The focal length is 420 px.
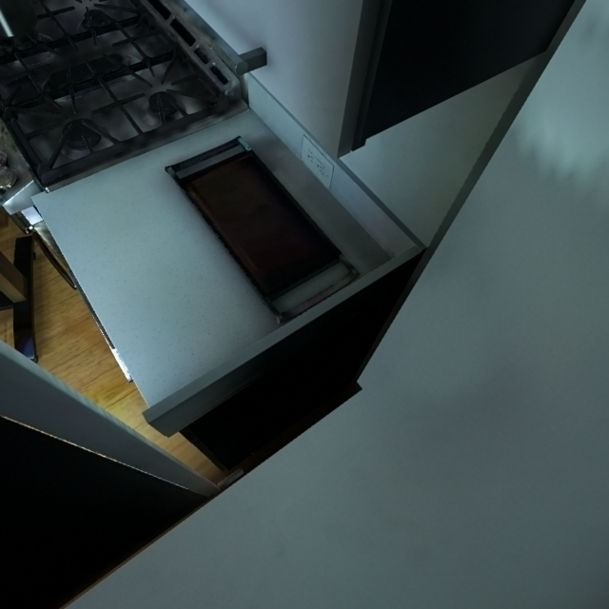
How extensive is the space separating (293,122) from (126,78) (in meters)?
0.604

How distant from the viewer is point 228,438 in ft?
3.756

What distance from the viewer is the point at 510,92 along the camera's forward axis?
573 mm

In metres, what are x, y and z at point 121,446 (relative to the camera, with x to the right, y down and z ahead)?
(-0.252, 0.196, 0.573)

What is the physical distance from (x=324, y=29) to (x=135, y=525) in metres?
1.165

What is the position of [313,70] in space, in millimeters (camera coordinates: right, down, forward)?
(8, -218, 388)

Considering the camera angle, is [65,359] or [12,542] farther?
[65,359]

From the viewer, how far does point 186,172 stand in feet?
3.532

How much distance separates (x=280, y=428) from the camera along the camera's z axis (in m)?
1.564

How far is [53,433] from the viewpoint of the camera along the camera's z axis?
0.426m

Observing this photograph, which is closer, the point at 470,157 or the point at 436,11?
the point at 436,11

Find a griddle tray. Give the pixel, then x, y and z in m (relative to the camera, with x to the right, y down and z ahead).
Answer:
(273, 262), at (-0.070, -0.096, 0.942)

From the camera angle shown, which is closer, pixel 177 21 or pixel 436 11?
pixel 436 11

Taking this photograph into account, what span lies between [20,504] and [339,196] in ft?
2.842

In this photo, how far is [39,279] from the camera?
1909 millimetres

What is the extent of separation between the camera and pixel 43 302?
73.16 inches

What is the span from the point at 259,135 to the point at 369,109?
0.842 m

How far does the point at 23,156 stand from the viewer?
101.9 centimetres
